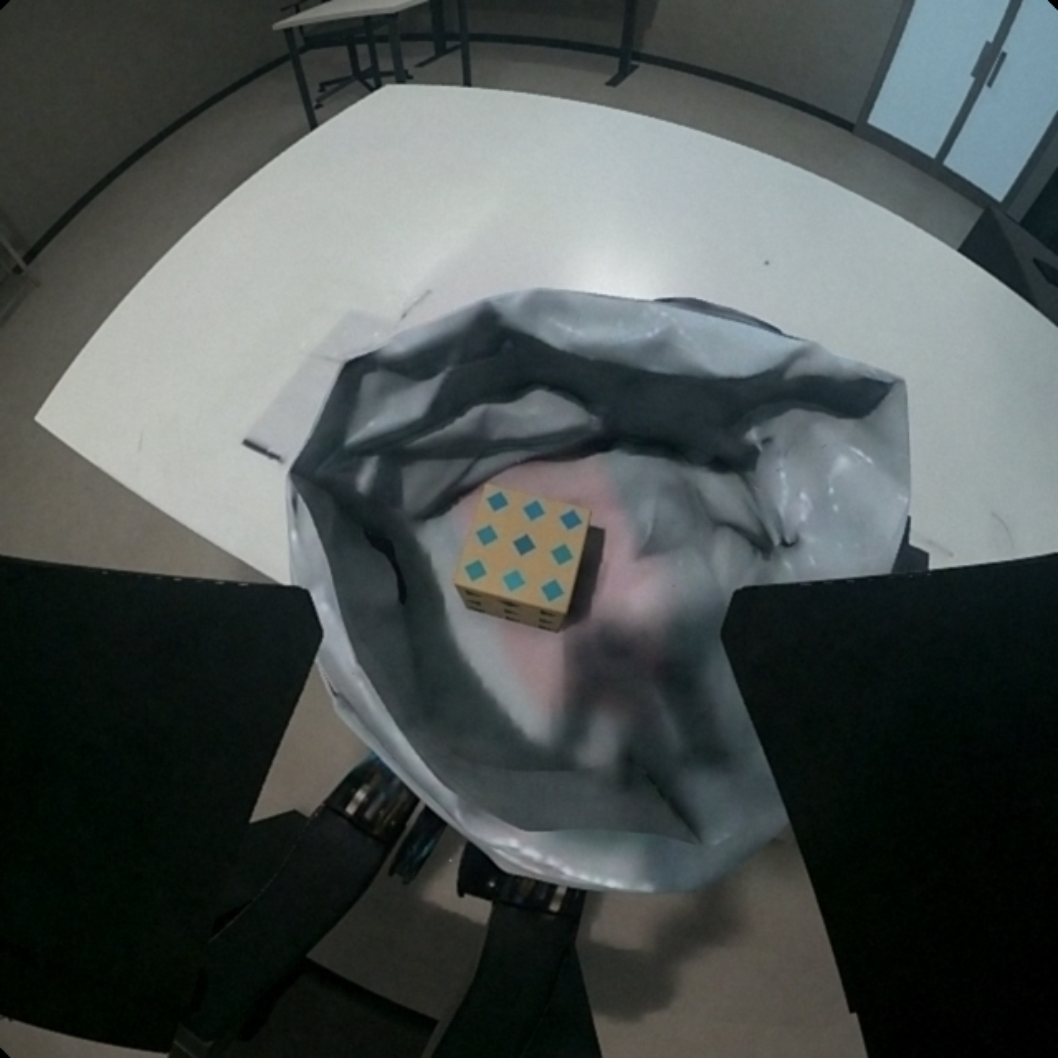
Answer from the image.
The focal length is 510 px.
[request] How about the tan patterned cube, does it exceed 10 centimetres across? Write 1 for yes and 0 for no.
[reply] 0
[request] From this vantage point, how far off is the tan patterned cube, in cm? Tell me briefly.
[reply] The tan patterned cube sits about 25.0 centimetres away.
